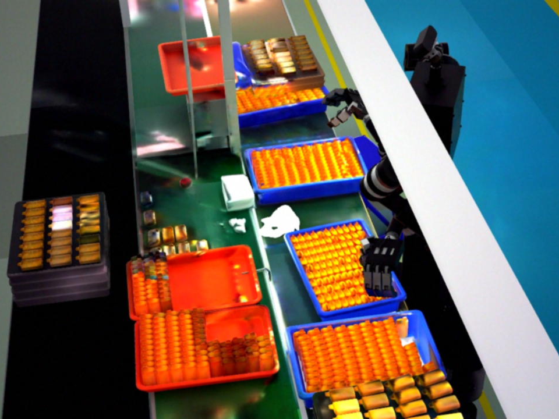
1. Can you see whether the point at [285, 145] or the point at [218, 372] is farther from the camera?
point at [285, 145]
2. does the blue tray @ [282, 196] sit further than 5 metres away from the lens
No.
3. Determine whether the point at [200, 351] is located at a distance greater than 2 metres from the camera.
Yes.
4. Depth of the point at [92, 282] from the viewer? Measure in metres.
3.40
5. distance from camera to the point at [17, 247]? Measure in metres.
3.46
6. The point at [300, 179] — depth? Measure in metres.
3.86
